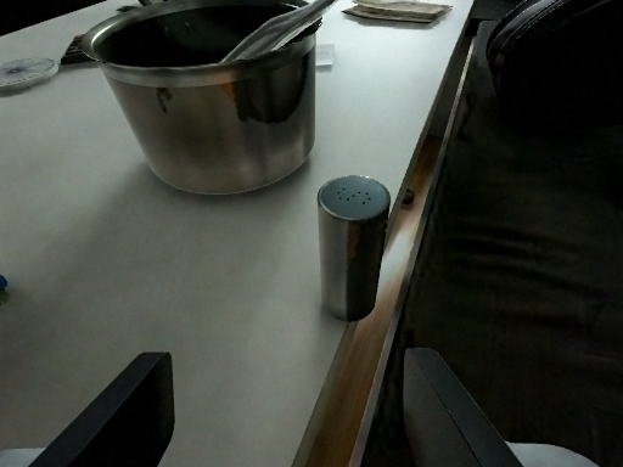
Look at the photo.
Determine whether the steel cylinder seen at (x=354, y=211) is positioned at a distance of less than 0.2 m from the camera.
Yes
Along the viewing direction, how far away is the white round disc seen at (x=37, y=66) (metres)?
0.493
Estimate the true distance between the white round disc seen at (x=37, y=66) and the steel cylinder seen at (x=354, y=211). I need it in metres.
0.570
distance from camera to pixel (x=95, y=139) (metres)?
0.362
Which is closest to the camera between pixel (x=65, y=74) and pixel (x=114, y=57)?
pixel (x=114, y=57)
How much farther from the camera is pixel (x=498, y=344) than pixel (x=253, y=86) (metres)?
0.185
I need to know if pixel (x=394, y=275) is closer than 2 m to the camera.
Yes
